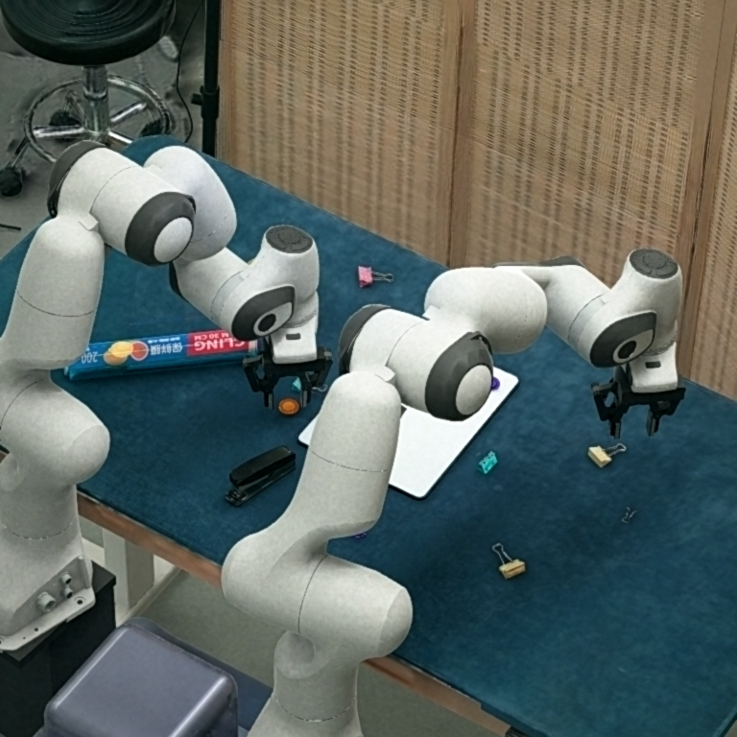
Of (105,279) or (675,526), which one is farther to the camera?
(105,279)

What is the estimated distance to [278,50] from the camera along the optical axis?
211.99 inches

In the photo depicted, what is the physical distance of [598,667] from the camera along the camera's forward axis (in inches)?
164.44

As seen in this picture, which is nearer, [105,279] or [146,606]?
[105,279]

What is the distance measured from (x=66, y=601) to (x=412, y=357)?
2.514ft

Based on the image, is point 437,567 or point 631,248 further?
point 631,248

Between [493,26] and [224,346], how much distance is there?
2.922 ft

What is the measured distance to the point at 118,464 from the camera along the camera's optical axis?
4.425 metres

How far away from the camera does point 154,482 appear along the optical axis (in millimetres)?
4402

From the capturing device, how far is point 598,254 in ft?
17.345

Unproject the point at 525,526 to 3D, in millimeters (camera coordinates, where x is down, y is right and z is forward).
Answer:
(233, 231, 4358)

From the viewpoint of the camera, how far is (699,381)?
5.293 meters

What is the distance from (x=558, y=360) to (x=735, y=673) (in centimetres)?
65.2

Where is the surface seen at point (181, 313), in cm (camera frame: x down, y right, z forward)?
(-8.7, -29.3, 465.2)

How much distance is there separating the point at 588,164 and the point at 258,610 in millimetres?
1613

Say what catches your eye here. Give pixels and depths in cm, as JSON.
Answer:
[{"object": "black stapler", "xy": [252, 483], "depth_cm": 437.2}, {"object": "stool", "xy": [36, 25], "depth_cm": 562.1}]

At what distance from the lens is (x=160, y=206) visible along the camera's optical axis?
3846 millimetres

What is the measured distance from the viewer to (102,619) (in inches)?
169.88
